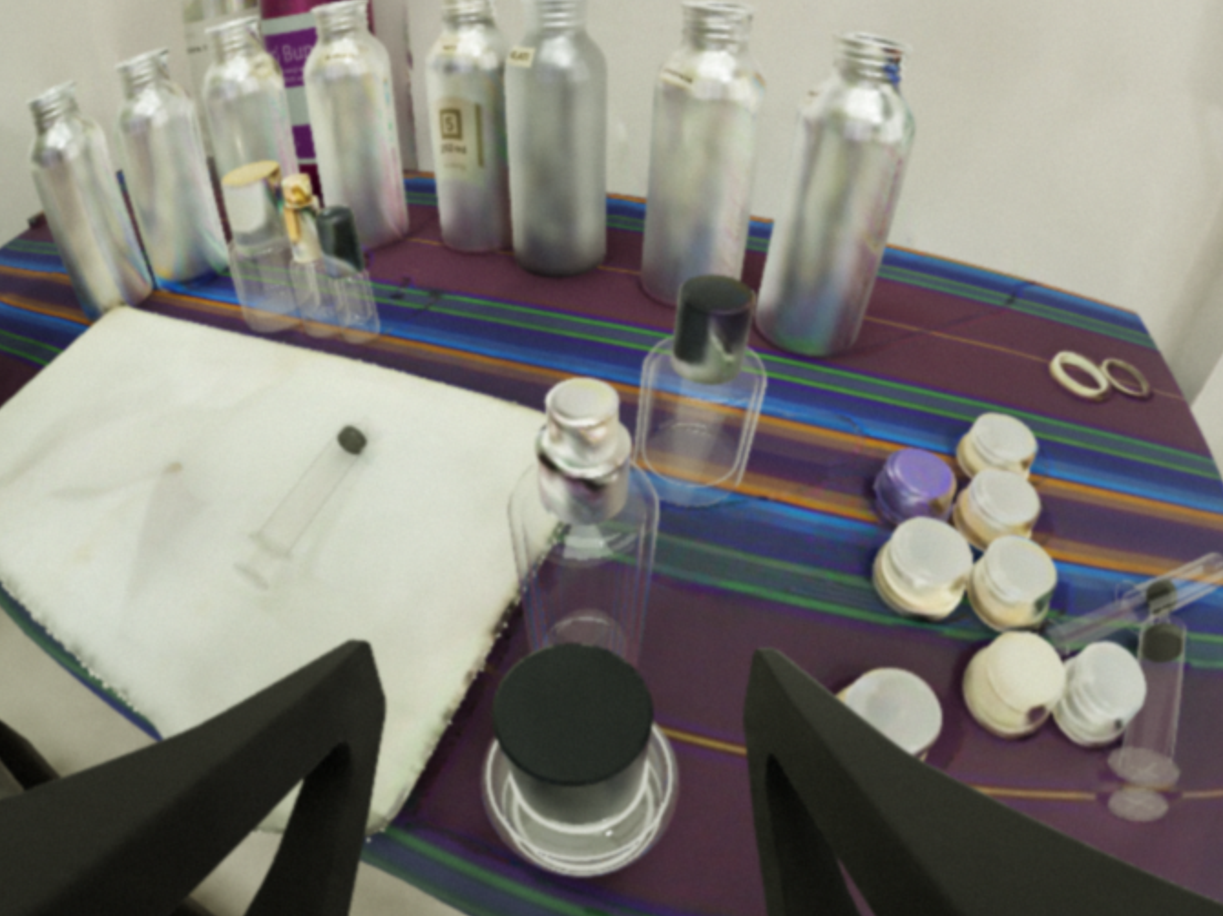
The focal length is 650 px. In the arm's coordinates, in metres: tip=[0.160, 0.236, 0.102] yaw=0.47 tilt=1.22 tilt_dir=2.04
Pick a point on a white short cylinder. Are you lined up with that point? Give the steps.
White short cylinder: pixel (1013, 570)
Where the gripper would land if it went straight down: (566, 732)
Gap right in the image ≈ 0.142 m
Gap up in the image ≈ 0.063 m
Image right, in the arm's axes = (cos(yaw), sin(yaw)) = (cos(0.47), sin(0.47)) = (0.892, 0.453)
Image up, in the arm's axes = (-sin(yaw), cos(yaw)) = (-0.453, 0.892)
Move = gap right * image right + gap up * image up = 0.142 * (0.892, 0.453) + 0.063 * (-0.453, 0.892) = (0.098, 0.121) m
New position = tip + move = (0.160, 0.236) + (0.098, 0.121) = (0.258, 0.357) m
Distance to move = sqrt(0.098^2 + 0.121^2) = 0.156 m
Lined up (within 0.02 m)? 0.156 >= 0.02, so no
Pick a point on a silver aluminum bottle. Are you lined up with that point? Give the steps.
Silver aluminum bottle: pixel (543, 75)
Where the gripper would land if it went straight down: (566, 732)
Gap right in the image ≈ -0.025 m
Gap up in the image ≈ 0.274 m
Image right, in the arm's axes = (cos(yaw), sin(yaw)) = (cos(0.47), sin(0.47)) = (0.892, 0.453)
Image up, in the arm's axes = (-sin(yaw), cos(yaw)) = (-0.453, 0.892)
Move = gap right * image right + gap up * image up = -0.025 * (0.892, 0.453) + 0.274 * (-0.453, 0.892) = (-0.146, 0.233) m
New position = tip + move = (0.160, 0.236) + (-0.146, 0.233) = (0.014, 0.469) m
Distance to move = sqrt((-0.146)^2 + 0.233^2) = 0.275 m
Lined up (within 0.02 m)? 0.275 >= 0.02, so no
